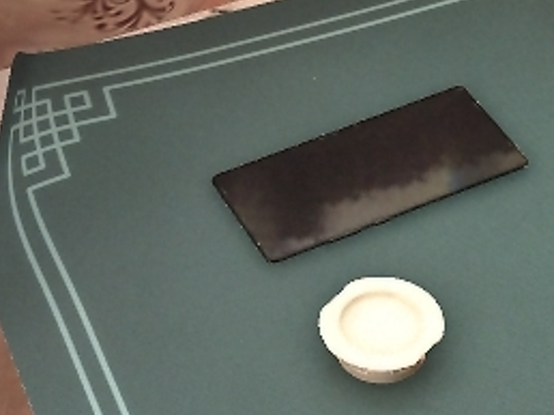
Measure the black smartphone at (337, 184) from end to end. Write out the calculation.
Physical size ≈ 17.7 cm
Opposite edges: (238, 221), (497, 126)
Size in the image = √((497 − 238)² + (221 − 126)²) = 276 px
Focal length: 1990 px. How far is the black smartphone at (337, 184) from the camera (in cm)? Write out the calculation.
Distance = focal length × physical size ÷ size in the image = 1990 × 17.7 ÷ 276 = 127.6 cm
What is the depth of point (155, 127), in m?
1.26
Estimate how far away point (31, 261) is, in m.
1.18
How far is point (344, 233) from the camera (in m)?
1.18
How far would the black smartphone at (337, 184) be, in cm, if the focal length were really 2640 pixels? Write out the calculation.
Distance = focal length × physical size ÷ size in the image = 2640 × 17.7 ÷ 276 = 169.3 cm
